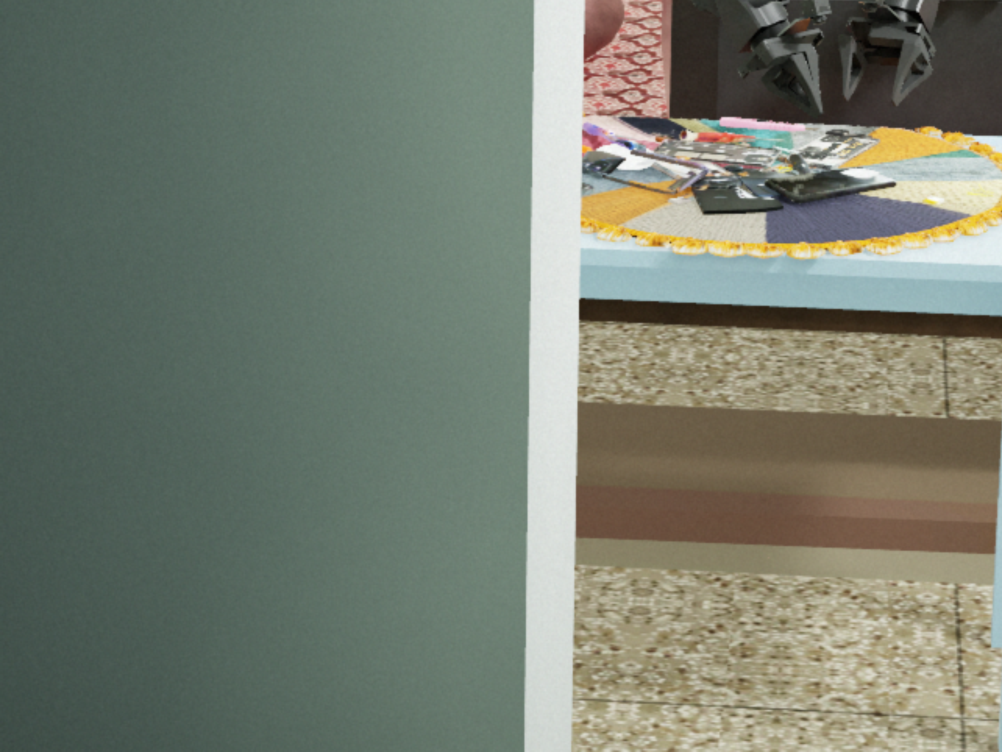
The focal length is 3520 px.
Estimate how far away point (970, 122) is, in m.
4.742
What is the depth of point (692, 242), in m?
3.977
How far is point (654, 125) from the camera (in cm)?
445.9
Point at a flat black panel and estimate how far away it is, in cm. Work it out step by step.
Position in the image: (737, 197)
Edges: (696, 201), (778, 201)
Span in pixels = 778 - 696 = 82 px
Actual span ~ 9.8 cm
Distance = focal length * actual span / span in pixels = 3520 * 9.8 / 82 = 420.7 cm
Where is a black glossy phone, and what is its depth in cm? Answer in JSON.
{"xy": [863, 183], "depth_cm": 420.2}
